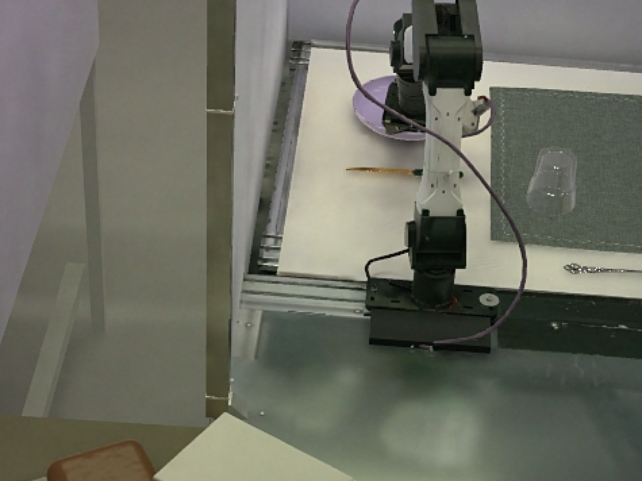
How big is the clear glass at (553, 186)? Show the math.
True size ≈ 11.2 cm
Edges: (547, 214), (563, 148)
Size in pixels = √((563 − 547)² + (214 − 148)²) = 68 px
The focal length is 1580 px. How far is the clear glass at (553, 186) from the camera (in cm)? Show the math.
Depth = focal length × true size ÷ size in pixels = 1580 × 11.2 ÷ 68 = 260.2 cm
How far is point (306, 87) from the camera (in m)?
2.887
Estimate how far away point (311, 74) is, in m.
2.923
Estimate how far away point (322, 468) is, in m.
1.957
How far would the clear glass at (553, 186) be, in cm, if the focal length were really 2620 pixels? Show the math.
Depth = focal length × true size ÷ size in pixels = 2620 × 11.2 ÷ 68 = 431.5 cm
